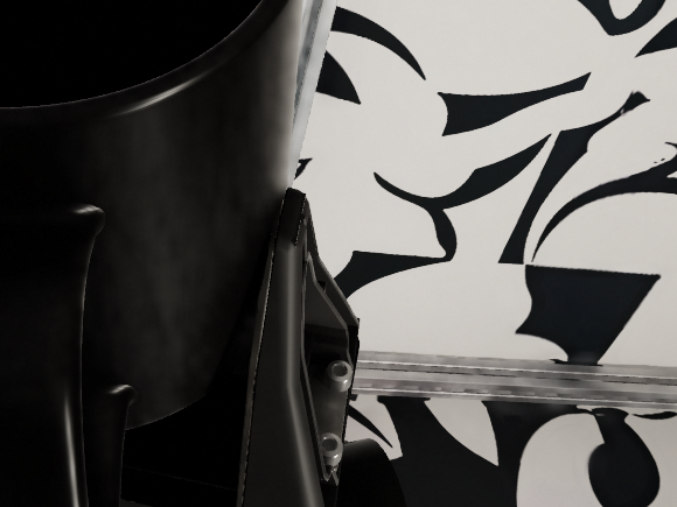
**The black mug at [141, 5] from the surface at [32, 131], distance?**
9.0 cm.

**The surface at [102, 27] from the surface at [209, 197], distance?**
7.9 cm.

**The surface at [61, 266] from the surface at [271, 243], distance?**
5.7 cm.

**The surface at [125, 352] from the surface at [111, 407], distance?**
1.4 cm.

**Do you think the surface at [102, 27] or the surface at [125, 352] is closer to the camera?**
The surface at [125, 352].

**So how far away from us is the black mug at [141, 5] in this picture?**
20.4 cm.

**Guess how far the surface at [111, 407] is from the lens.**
18.2 cm.

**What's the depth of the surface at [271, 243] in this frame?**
18.2 cm.

